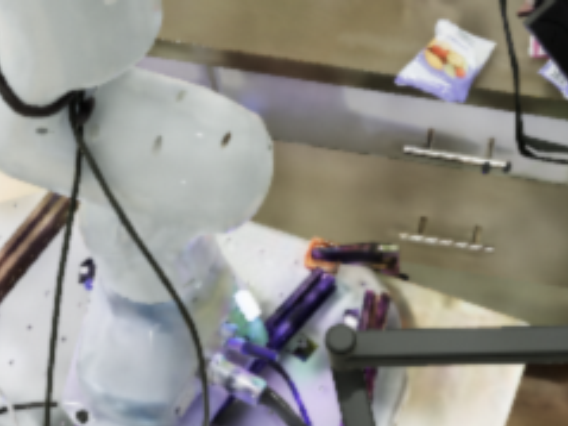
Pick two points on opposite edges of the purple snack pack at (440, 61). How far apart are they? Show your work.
Physical size ~ 6.5 cm
Edge pixels: (421, 50), (472, 79)
Size in the image = sqrt((472 - 421)**2 + (79 - 50)**2) = 59 px
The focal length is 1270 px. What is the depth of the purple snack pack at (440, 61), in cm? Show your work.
Depth = focal length * physical size / size in the image = 1270 * 6.5 / 59 = 139.9 cm
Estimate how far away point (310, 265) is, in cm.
133.1
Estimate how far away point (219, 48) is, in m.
1.437
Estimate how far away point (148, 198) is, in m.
0.925
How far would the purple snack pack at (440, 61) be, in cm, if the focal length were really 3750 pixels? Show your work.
Depth = focal length * physical size / size in the image = 3750 * 6.5 / 59 = 413.1 cm
